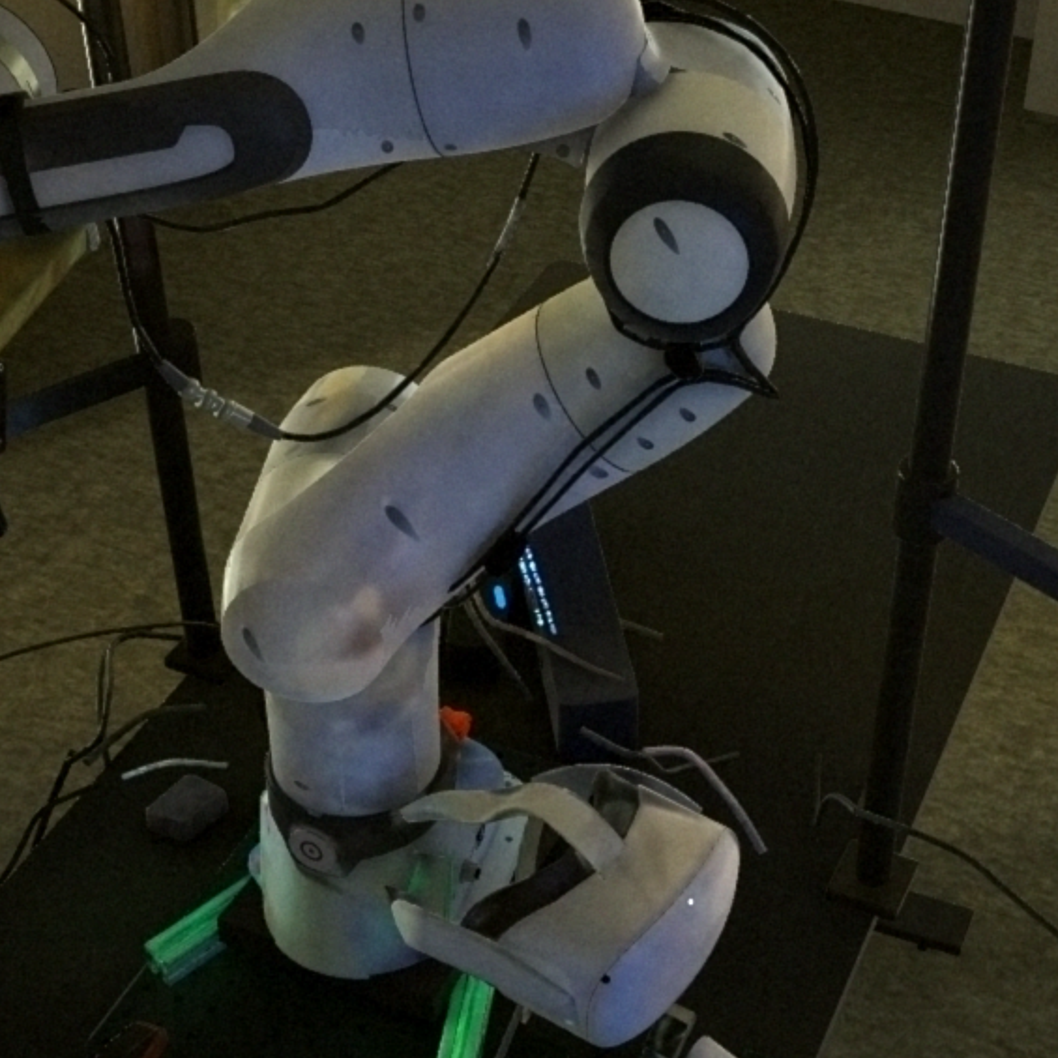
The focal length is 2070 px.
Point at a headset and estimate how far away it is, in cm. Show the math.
Location: (646, 911)
Edge pixels: (432, 794), (698, 971)
Apparent size = √((698 − 432)² + (971 − 794)²) = 320 px
Actual size ≈ 20.1 cm
Depth = focal length × actual size ÷ apparent size = 2070 × 20.1 ÷ 320 = 130.0 cm
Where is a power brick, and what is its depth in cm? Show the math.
Location: (193, 794)
Edge pixels: (155, 831), (215, 786)
Apparent size = √((215 − 155)² + (831 − 786)²) = 75 px
Actual size ≈ 5.5 cm
Depth = focal length × actual size ÷ apparent size = 2070 × 5.5 ÷ 75 = 151.8 cm
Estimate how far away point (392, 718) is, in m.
1.294
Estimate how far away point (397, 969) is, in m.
1.408
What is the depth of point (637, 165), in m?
1.000
